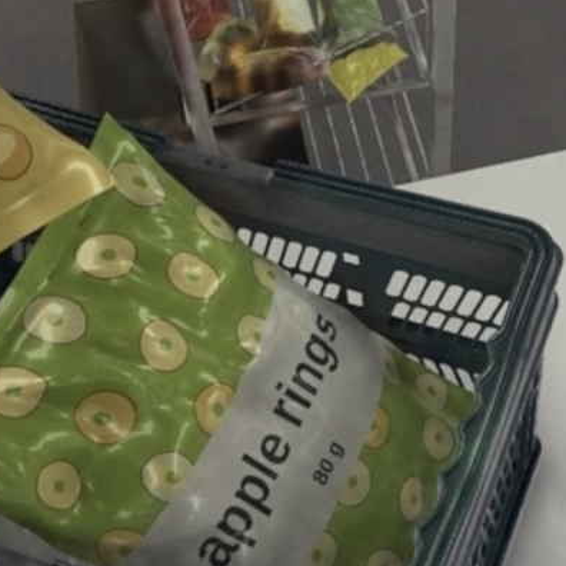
<question>the depth at the spot at (19, 293)?
[1] 18.3 in [2] 4.9 in [3] 9.5 in</question>
<answer>1</answer>
<question>Need depth of the dark teal crate @ (446, 249) from the camera.
[1] 5.8 in [2] 19.9 in [3] 10.7 in</question>
<answer>2</answer>
<question>What depth does the camera see the spot at (182, 192) at?
[1] 35.8 in [2] 19.7 in</question>
<answer>2</answer>
<question>How big is the depth gap between the spot at (26, 102) and the spot at (75, 299)?
[1] 6.6 in [2] 3.6 in</question>
<answer>2</answer>
<question>Compute the depth of the spot at (157, 406) in camera coordinates.
[1] 26.7 in [2] 18.1 in</question>
<answer>2</answer>
<question>How far is the spot at (475, 256) from me, looking through this camera?
[1] 144.7 in [2] 74.5 in [3] 19.8 in [4] 38.4 in</question>
<answer>3</answer>
<question>Give the 3D distance separating the dark teal crate @ (446, 249) and the spot at (270, 339).
[1] 1.7 in [2] 3.2 in</question>
<answer>2</answer>
<question>Give me the depth of the spot at (270, 339).
[1] 154.7 in [2] 38.4 in [3] 19.1 in [4] 77.1 in</question>
<answer>3</answer>
